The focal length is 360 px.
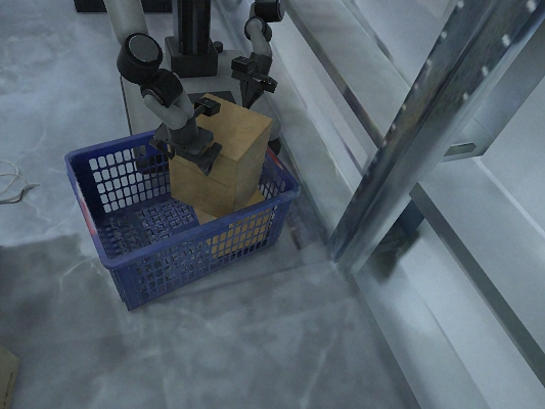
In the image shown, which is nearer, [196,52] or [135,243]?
[135,243]

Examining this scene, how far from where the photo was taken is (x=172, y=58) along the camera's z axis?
116.8 cm

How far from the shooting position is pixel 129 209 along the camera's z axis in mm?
1094

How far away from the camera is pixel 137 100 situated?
1.13 metres

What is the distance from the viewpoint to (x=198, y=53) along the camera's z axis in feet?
3.91

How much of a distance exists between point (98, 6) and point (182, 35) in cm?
97.4

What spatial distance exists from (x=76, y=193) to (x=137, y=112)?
39.7 centimetres

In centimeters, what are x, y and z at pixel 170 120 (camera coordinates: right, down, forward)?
(-18.3, -14.9, 64.0)

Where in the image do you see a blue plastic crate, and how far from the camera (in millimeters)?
(103,238), 1020 millimeters

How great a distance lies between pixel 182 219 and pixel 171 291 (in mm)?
229

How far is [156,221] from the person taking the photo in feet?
3.56

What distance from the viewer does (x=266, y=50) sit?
2.850 feet

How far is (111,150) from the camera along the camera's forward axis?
91.1 cm

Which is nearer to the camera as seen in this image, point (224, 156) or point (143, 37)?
point (143, 37)

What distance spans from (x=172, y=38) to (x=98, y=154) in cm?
55.2

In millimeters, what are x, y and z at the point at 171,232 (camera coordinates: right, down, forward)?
(-302, 84, 1070)

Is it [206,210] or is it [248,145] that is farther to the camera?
[206,210]

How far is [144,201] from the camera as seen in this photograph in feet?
3.67
